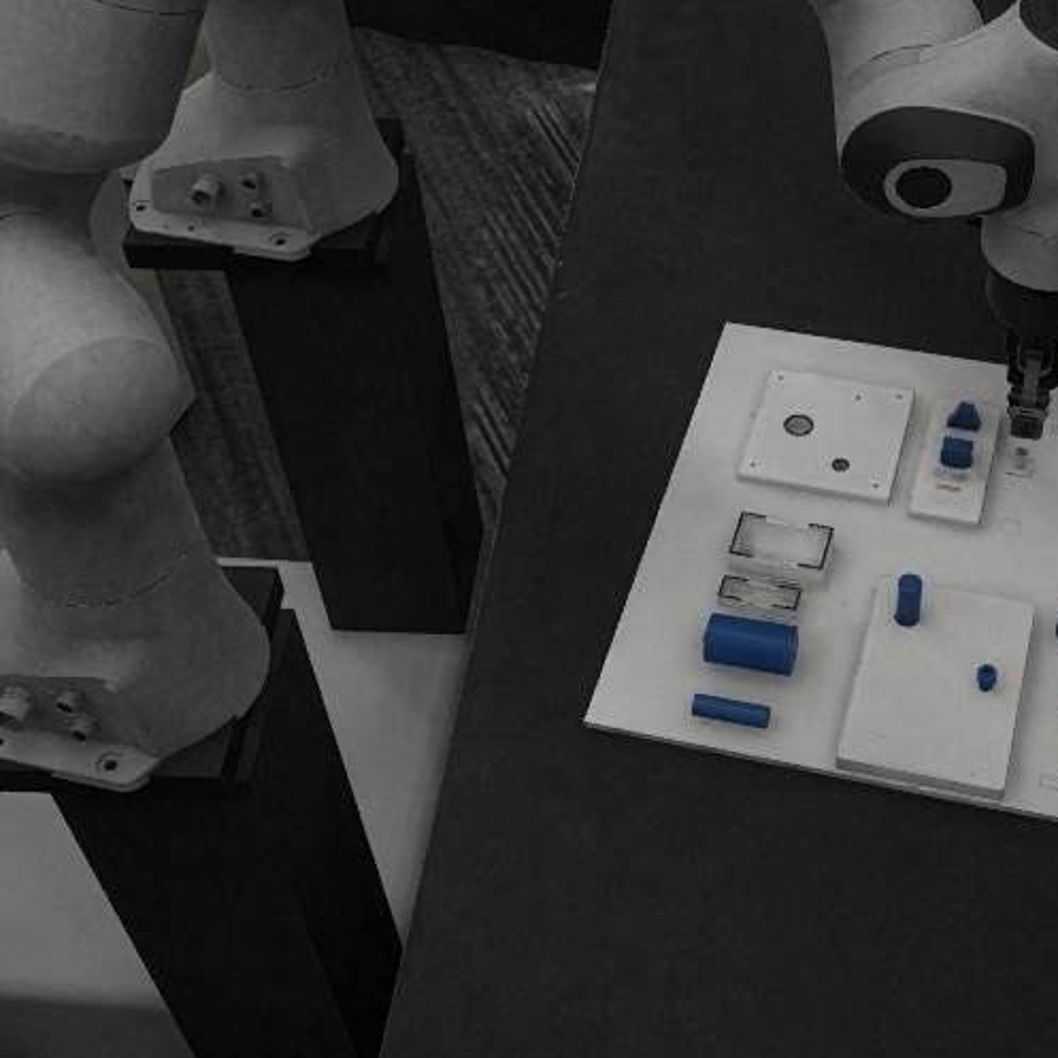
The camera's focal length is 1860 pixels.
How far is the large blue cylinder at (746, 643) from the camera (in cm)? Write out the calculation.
Physical size ≈ 6.2 cm
Edges: (702, 636), (796, 652)
Size in the image = √((796 - 702)² + (652 - 636)²) = 95 px
Distance from the camera = focal length · physical size / size in the image = 1860 · 6.2 / 95 = 121.4 cm
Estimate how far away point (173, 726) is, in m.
1.174
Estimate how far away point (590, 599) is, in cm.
128.6
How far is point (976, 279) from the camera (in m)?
1.487
